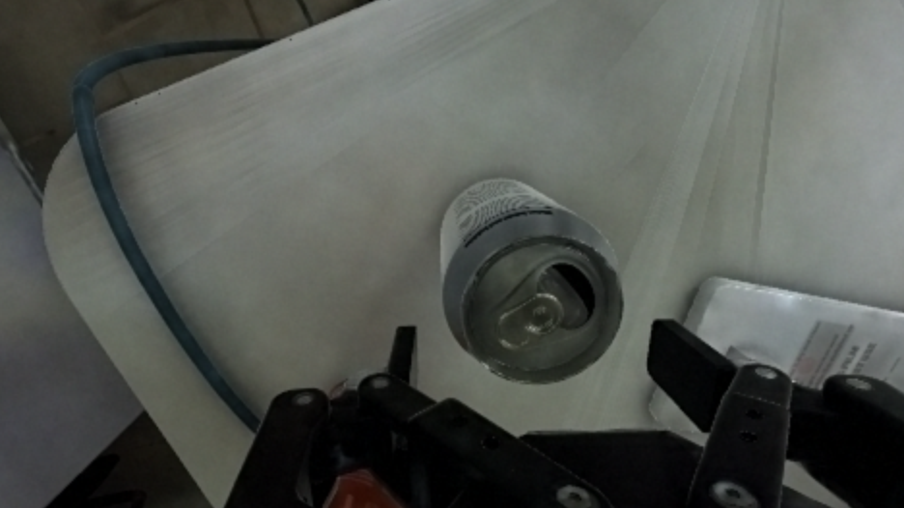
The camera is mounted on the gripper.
- In the tool frame, what is the left/right and up/down move toward pixel [866, 155] in inches? No need to be exact.
= right 8, then up 2
- Where along the depth axis is pixel [866, 155], counting from the camera in inches? No need to be exact.
= 10
